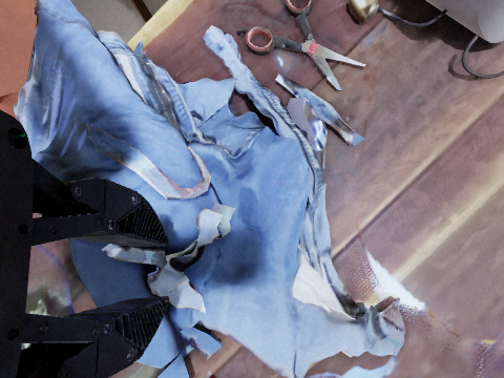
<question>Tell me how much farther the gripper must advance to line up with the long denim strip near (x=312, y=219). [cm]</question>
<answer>9.3</answer>
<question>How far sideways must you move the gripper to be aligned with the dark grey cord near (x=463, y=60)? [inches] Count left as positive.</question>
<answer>-10.5</answer>
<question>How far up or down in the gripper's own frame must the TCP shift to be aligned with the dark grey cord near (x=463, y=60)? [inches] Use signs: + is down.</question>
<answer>-7.9</answer>
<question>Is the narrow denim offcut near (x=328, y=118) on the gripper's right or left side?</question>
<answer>right</answer>
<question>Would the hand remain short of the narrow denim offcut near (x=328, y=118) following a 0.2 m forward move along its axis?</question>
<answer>no</answer>
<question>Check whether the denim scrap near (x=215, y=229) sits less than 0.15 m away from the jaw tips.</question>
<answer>yes</answer>
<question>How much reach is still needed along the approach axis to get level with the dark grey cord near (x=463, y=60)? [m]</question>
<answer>0.079</answer>
